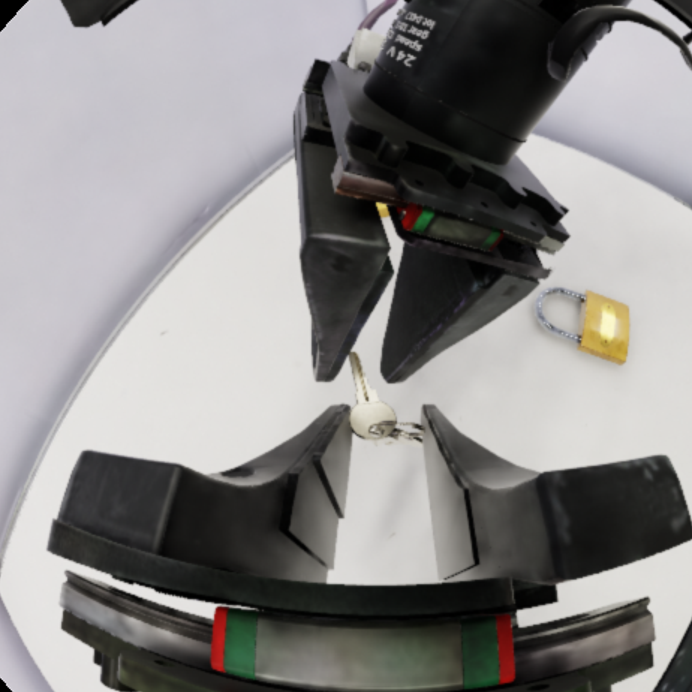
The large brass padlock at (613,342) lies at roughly 25.1 cm from the camera.
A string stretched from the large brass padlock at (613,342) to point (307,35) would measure 61.5 cm.
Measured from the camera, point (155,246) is 43.1 cm away.
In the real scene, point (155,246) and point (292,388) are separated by 30.9 cm, point to point.
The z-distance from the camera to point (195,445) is 30.4 cm.
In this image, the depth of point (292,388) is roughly 31.1 cm.
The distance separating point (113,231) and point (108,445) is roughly 25.7 cm.
